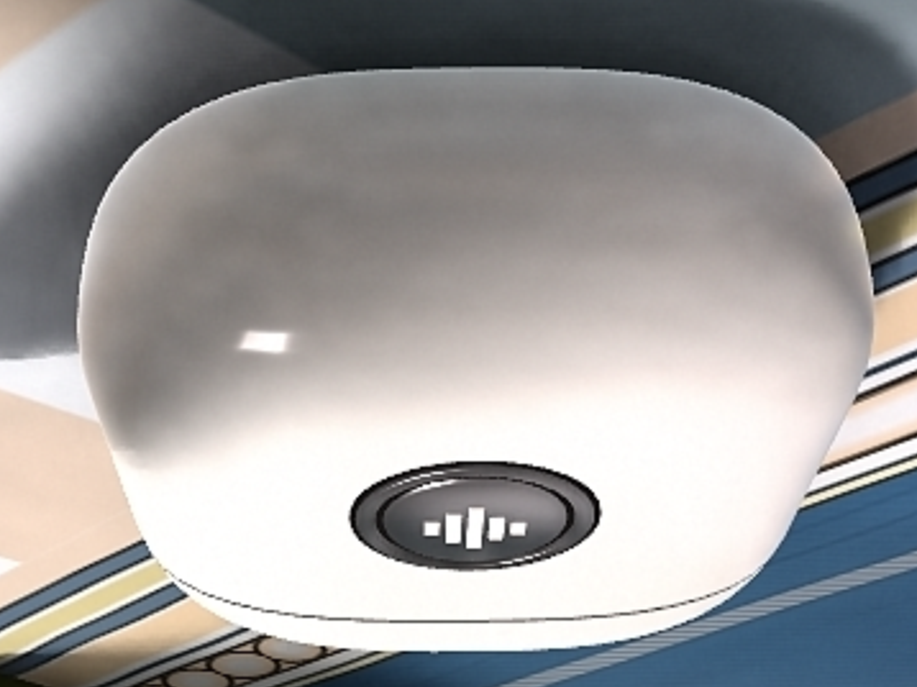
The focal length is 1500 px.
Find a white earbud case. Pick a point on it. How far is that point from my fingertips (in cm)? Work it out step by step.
Where the fingertips would meet: pixel (463, 548), depth ≈ 10.0 cm
White earbud case: pixel (485, 462), depth ≈ 8.4 cm
Ahead = object depth − fingertip depth = 8.4 − 10.0 = -1.6 cm
Right of the fingertips ≈ 0.1 cm
Down from the fingertips ≈ -0.6 cm
Straight-line distance = √(ahead² + right² + down²) = √((-1.6)² + 0.1² + (-0.6)²) = 1.7 cm
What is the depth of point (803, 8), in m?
0.082
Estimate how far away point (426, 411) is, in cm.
8.0
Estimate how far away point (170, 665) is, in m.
0.172
